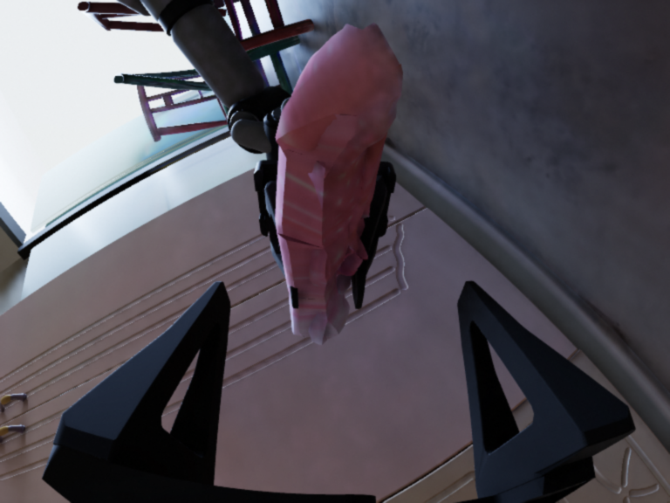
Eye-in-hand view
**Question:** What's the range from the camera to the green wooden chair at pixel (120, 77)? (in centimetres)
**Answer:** approximately 89.5 centimetres

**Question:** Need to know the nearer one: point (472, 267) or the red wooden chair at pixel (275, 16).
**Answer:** point (472, 267)

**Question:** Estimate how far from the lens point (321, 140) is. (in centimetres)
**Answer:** approximately 12.0 centimetres

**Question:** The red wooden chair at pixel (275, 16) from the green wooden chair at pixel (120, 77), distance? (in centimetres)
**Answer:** approximately 54.3 centimetres

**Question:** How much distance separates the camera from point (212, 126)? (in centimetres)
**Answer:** approximately 152.3 centimetres

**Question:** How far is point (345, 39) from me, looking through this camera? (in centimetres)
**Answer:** approximately 10.3 centimetres

